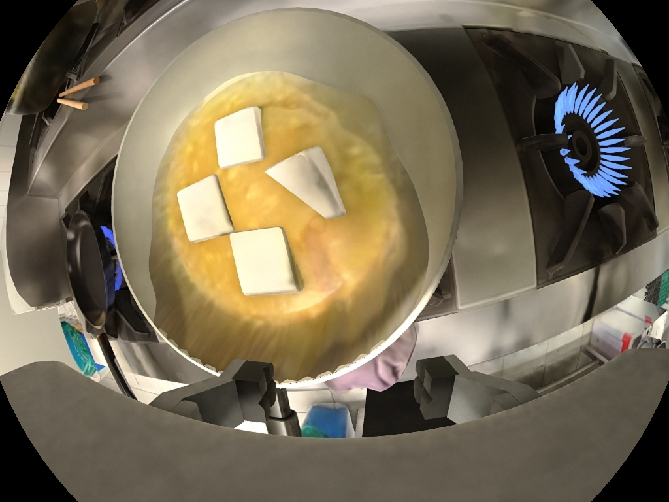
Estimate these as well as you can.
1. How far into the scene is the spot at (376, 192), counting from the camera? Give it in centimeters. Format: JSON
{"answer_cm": 17.3}
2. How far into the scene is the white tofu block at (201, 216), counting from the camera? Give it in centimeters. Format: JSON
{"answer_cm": 19.3}
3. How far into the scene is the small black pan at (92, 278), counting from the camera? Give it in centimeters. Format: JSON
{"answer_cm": 28.4}
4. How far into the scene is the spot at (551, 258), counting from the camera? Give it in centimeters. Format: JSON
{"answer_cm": 18.9}
